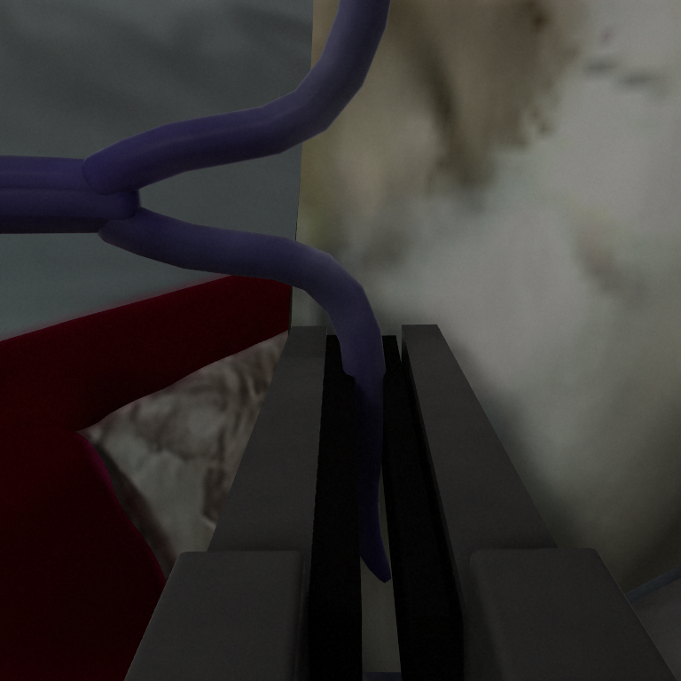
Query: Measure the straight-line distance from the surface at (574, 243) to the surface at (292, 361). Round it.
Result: 4 cm
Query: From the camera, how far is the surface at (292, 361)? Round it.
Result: 7 cm
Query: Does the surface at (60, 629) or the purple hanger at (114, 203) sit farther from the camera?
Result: the surface at (60, 629)
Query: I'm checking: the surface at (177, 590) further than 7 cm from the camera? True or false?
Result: false
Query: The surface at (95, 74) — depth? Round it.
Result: 37 cm
